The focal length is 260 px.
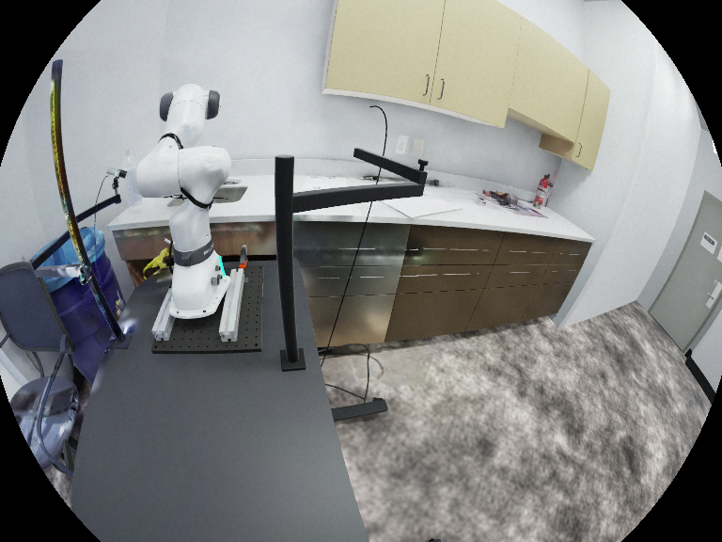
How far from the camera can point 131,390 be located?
394 mm

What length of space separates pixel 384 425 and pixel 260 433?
89.3cm

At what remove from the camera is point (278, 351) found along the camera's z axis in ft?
1.957

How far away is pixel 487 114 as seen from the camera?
3.569ft

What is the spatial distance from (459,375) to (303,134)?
1.700m

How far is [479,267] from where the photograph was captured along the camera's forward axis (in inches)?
52.04

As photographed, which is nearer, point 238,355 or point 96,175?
point 238,355

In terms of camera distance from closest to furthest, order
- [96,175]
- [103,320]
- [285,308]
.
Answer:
[285,308] < [103,320] < [96,175]

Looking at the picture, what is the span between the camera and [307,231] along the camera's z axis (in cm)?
100.9

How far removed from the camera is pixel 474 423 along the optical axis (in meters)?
1.143

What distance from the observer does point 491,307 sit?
1.537m

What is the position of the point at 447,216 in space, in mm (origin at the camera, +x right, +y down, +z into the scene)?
(399, -251, 1138)

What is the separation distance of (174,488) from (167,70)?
1.811 m

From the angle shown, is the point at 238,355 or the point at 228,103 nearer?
the point at 238,355

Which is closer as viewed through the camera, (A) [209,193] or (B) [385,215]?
(A) [209,193]

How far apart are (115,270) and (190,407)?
4.612 feet

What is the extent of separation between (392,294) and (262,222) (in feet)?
2.319

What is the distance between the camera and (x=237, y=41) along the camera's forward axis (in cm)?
89.2

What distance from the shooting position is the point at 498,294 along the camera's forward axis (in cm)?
149.0

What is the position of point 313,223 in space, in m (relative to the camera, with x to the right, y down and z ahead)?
(-0.187, -0.187, 0.997)

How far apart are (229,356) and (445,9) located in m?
1.622

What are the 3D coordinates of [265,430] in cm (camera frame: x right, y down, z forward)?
(-19.0, 31.7, 42.4)

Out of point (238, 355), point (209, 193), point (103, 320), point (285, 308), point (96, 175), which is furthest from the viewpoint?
point (96, 175)
